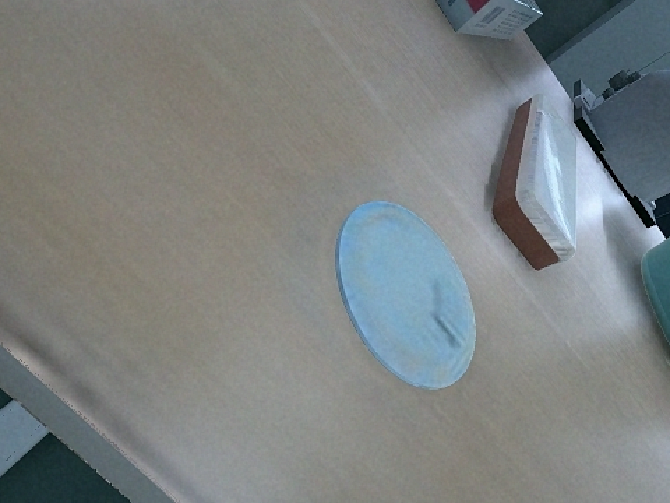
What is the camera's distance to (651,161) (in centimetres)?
46.1

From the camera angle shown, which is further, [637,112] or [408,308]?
[637,112]

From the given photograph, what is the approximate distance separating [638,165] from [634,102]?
74 millimetres

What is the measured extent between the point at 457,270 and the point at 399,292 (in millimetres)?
41

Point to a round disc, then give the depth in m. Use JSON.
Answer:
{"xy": [378, 267], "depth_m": 0.131}

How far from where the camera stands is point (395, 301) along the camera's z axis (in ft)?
0.425

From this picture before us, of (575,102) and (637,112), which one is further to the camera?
(575,102)

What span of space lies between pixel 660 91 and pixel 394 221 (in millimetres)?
493

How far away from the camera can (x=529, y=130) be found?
0.262 meters

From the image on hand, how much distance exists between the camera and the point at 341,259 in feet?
0.403

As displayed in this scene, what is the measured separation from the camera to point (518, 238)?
209 mm

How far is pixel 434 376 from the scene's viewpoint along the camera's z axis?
0.127 m

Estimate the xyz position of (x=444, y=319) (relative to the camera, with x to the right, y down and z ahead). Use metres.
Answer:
(0.040, 0.024, 0.142)

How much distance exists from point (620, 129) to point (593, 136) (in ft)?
0.101

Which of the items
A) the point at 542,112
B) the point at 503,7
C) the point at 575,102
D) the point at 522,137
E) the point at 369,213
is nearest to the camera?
the point at 369,213

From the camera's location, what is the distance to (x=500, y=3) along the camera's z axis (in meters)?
0.313

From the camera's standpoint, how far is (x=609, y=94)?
0.509 m

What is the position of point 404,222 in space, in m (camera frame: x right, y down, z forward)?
(0.027, -0.011, 0.152)
